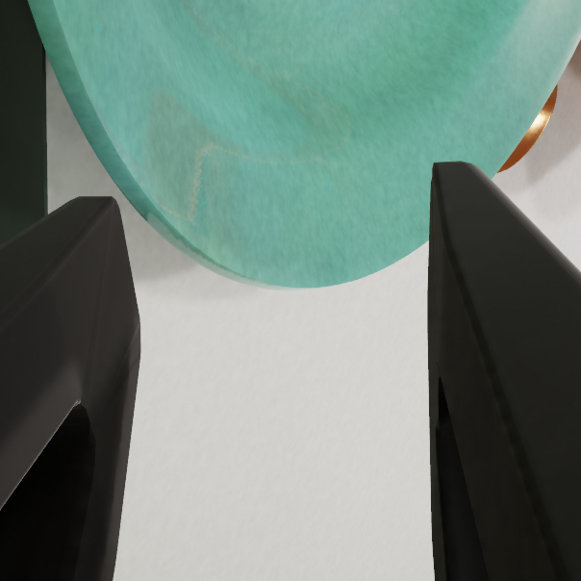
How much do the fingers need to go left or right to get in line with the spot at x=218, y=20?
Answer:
left by 2.6 cm
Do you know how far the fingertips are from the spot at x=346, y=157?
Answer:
17.2 cm
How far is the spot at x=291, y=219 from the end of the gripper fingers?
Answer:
14.7 cm
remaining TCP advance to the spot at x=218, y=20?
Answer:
13.8 cm
